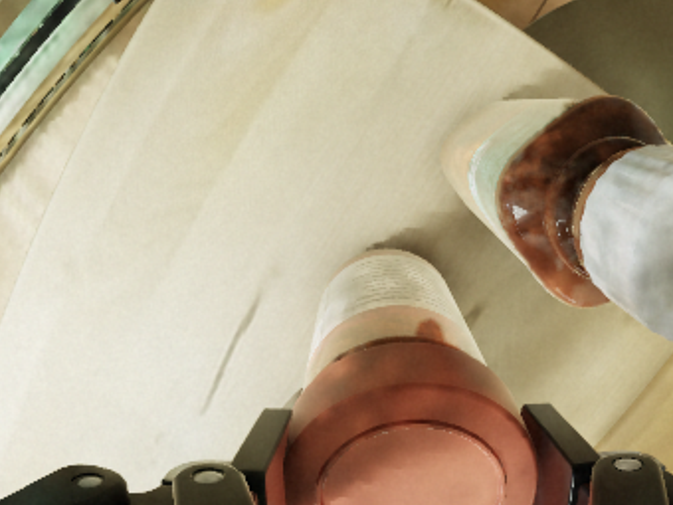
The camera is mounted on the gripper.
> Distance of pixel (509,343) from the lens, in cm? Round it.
23 cm
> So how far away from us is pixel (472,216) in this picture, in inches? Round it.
8 in
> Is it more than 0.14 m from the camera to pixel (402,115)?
Yes
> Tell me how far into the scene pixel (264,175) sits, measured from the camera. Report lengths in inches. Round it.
8 in
